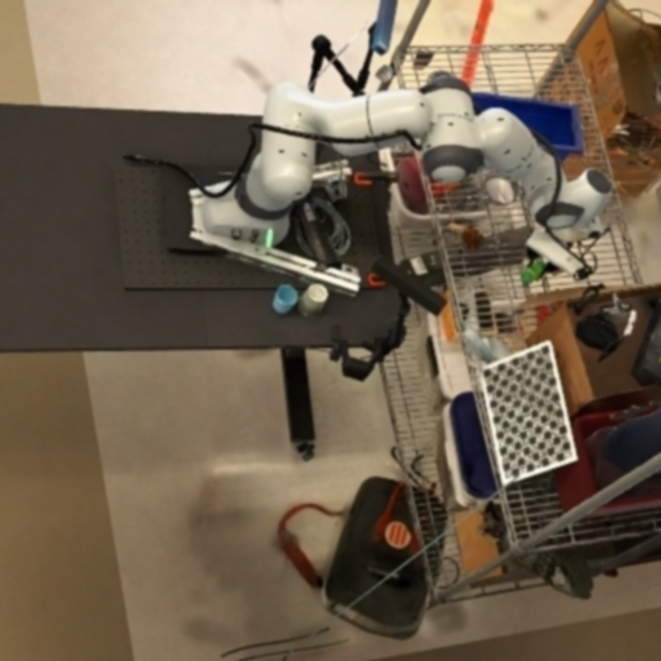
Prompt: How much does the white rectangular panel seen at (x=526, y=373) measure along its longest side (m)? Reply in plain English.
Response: Maybe 0.30 m.

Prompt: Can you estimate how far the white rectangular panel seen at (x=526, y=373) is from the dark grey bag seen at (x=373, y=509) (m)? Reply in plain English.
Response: Around 0.76 m.

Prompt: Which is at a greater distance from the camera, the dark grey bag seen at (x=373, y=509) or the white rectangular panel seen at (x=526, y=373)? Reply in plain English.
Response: Probably the dark grey bag.

